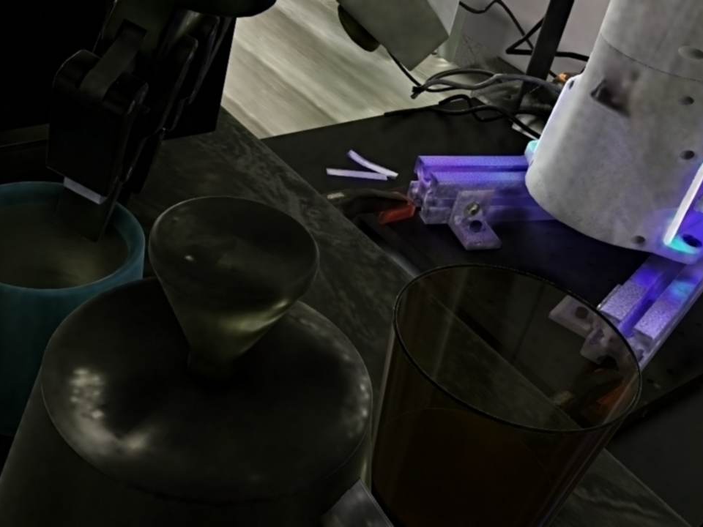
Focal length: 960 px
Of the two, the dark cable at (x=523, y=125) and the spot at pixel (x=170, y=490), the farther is the dark cable at (x=523, y=125).
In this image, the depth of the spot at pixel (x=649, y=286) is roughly 75.4 cm.
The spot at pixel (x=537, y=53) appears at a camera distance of 108.5 cm.
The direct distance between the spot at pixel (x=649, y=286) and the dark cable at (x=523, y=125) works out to 27.7 cm.
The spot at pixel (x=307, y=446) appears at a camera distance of 23.6 cm.
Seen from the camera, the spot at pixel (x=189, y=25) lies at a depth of 38.2 cm.
